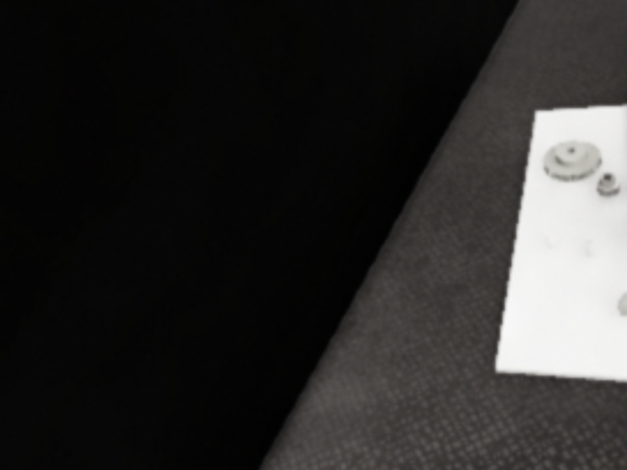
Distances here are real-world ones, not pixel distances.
the spot at x=598, y=415 → the spot at x=492, y=392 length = 3.7 in
the large gray gear at x=588, y=160 z distance from camera = 33.9 in
depth to the spot at x=399, y=355 = 30.6 in
lens-to-spot at x=289, y=452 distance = 29.1 in
the spot at x=616, y=323 distance from viewpoint = 28.3 in
estimated 3D distance, the large gray gear at x=588, y=160 to the spot at x=303, y=434 = 17.2 in
true distance the spot at x=289, y=452 to the spot at x=489, y=229 = 13.0 in
